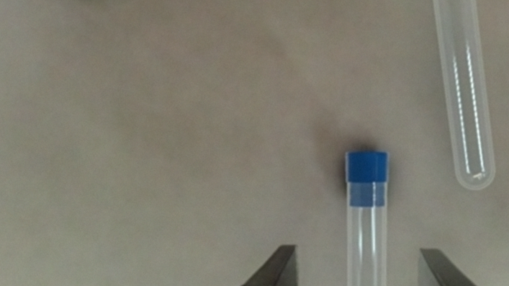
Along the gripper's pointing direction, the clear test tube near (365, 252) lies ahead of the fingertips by 0.5 inches.
